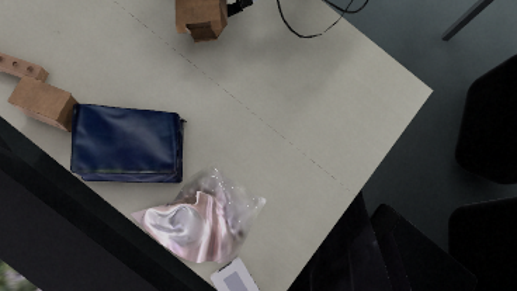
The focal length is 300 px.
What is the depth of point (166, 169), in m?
0.650
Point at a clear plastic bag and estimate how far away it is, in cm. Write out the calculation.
Position in the image: (217, 214)
Edge pixels: (171, 251), (227, 178)
Size in pixels = √((227 - 171)² + (251 - 178)²) = 92 px
Actual size ≈ 20.7 cm
Depth = focal length · actual size / size in pixels = 300 · 20.7 / 92 = 67.5 cm
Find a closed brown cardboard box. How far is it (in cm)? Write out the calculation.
Position in the image: (54, 99)
Edge pixels: (38, 119), (51, 86)
Size in pixels = √((51 - 38)² + (119 - 86)²) = 35 px
Actual size ≈ 7.6 cm
Depth = focal length · actual size / size in pixels = 300 · 7.6 / 35 = 65.1 cm
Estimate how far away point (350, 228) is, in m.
0.950
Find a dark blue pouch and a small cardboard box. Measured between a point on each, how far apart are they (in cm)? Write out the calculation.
Dark blue pouch: at (118, 152), depth ≈ 64.5 cm
Small cardboard box: at (212, 7), depth ≈ 66.6 cm
Gap across the image ≈ 37.6 cm
Depth gap = 66.6 - 64.5 = 2.1 cm
Total distance = √(gap across the image² + depth gap²) = √(37.6² + 2.1²) = 37.7 cm
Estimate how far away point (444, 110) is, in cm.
176.8
